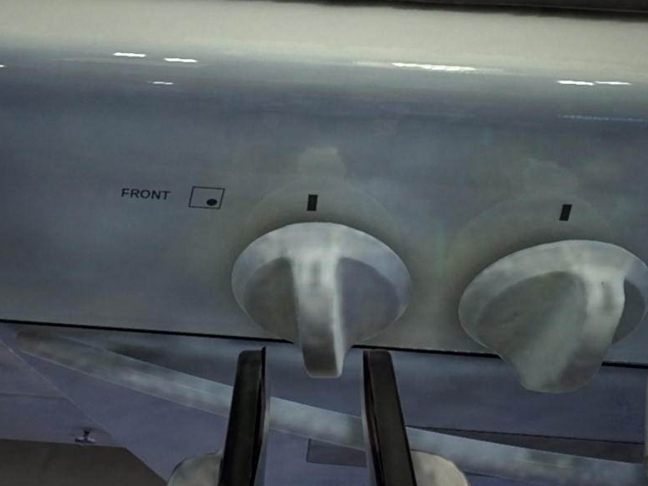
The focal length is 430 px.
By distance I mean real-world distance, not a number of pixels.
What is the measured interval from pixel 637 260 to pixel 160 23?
0.154 metres

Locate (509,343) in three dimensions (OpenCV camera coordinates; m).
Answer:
(0.062, 0.033, 0.149)

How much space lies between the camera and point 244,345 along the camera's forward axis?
0.691 ft

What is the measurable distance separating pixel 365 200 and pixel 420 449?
12.0 centimetres

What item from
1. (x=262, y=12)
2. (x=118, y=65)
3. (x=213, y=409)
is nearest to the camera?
(x=118, y=65)

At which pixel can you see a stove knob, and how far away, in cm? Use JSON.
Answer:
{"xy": [544, 341], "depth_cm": 13.7}

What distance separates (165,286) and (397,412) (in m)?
0.095

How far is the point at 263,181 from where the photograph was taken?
129mm

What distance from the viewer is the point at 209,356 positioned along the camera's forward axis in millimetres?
224

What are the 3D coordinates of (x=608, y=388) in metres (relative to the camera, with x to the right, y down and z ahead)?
(0.147, 0.074, 0.234)

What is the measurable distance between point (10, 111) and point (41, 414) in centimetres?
64.3

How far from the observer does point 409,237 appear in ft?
0.464

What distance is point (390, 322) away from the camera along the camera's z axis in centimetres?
14.6

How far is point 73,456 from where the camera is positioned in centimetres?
85.4

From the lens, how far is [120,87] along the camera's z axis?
107 millimetres

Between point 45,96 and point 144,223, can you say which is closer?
point 45,96

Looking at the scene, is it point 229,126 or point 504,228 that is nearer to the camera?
point 229,126

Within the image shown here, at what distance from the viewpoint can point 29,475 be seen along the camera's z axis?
0.830 meters
